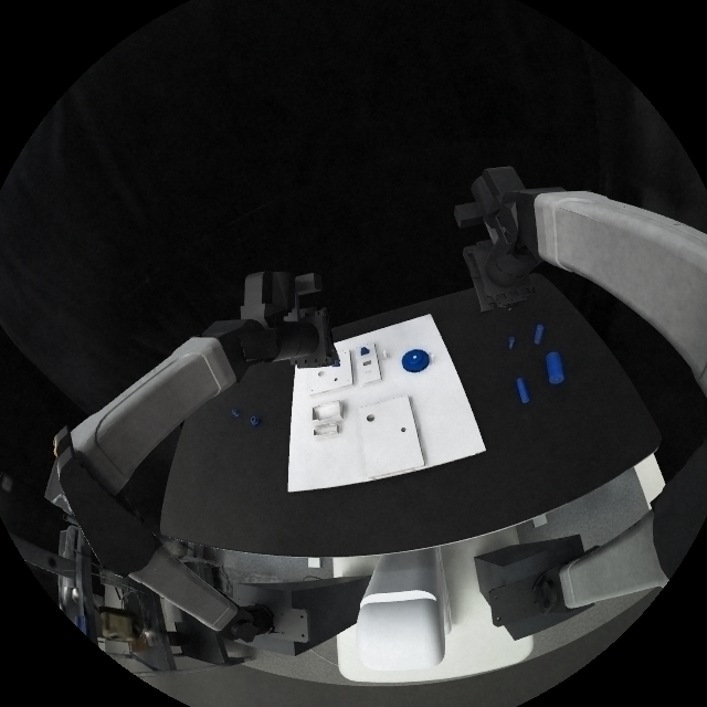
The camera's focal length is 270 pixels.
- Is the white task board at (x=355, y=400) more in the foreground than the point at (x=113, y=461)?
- nope
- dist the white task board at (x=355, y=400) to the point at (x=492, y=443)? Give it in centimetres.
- approx. 29.7 centimetres
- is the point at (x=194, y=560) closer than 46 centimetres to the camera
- nope
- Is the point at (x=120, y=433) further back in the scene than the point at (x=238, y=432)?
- nope
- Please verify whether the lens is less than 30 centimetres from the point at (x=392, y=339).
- nope
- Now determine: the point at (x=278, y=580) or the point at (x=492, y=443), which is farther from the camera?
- the point at (x=278, y=580)
